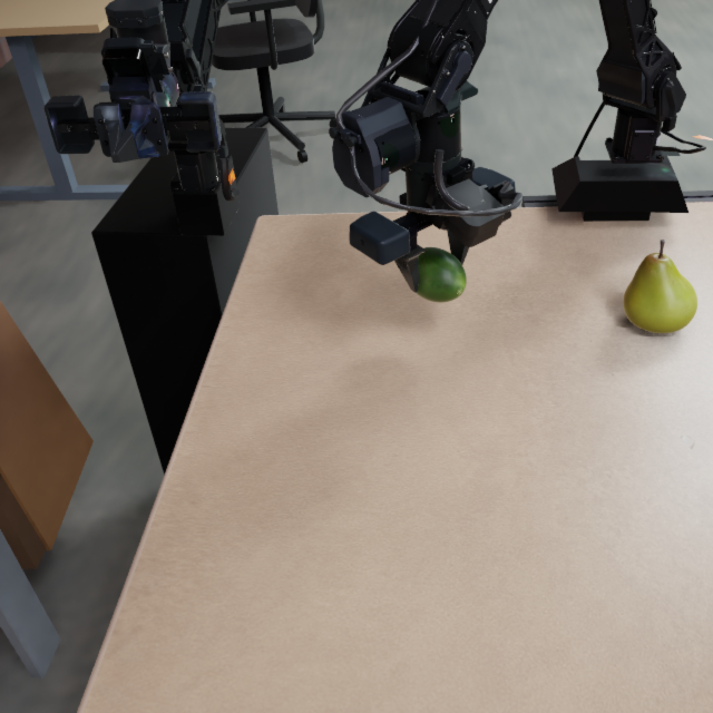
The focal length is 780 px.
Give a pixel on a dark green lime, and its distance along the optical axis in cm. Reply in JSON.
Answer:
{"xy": [447, 273], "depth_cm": 84.1}

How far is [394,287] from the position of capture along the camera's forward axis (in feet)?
3.31

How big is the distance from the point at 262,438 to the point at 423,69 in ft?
1.28

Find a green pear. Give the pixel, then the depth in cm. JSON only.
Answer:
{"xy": [650, 305], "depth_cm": 87.1}

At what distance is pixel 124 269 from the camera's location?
1.28m

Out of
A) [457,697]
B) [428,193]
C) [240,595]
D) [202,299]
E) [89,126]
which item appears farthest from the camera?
[202,299]

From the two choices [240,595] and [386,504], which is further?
[386,504]

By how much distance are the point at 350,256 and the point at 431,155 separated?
1.106 ft

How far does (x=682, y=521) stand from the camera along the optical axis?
69.2cm

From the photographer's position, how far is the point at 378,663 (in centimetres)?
60.7

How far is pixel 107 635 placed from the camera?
2.110 ft

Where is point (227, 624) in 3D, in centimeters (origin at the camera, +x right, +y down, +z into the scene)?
(-10.5, 22.0, 64.3)

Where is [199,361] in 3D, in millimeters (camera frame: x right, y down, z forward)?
(-276, 9, 1381)

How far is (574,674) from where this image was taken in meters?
0.59

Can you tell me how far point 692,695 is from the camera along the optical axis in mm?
571

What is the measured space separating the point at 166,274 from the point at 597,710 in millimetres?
937

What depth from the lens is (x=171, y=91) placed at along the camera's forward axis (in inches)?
36.51

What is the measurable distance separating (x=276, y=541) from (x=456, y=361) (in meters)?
0.30

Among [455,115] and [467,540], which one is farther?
[455,115]
